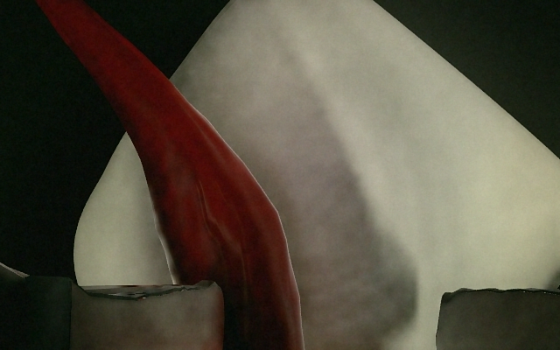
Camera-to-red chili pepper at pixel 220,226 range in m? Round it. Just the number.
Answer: 0.11
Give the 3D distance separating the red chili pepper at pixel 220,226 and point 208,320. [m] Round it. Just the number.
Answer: 0.02
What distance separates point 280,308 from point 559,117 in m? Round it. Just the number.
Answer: 0.13
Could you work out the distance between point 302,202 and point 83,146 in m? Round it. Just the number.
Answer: 0.13
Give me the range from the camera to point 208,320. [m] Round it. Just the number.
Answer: 0.09
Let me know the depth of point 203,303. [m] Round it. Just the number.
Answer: 0.08
